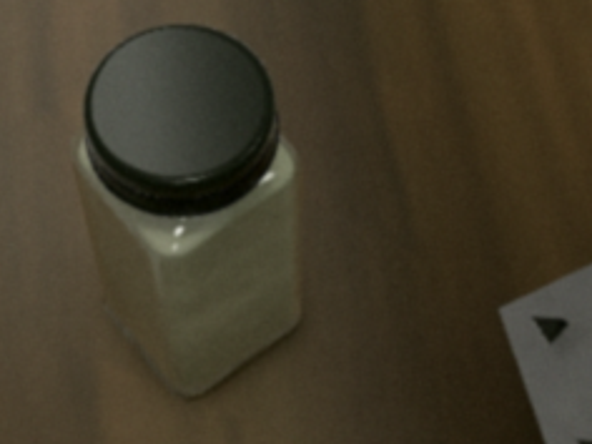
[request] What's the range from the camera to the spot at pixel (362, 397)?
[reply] Close to 0.411 metres.
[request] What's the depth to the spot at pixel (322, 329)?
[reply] Somewhere near 0.420 metres.
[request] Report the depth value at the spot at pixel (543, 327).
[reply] I'd estimate 0.192 metres.
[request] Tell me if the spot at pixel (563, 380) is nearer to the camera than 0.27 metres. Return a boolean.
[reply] true
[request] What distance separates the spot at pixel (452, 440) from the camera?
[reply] Roughly 0.406 metres from the viewpoint.
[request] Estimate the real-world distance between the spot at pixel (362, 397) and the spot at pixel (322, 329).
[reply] Approximately 0.021 metres.
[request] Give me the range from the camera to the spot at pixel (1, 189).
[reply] Estimated at 0.439 metres.
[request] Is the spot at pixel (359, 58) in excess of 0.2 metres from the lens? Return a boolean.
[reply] true
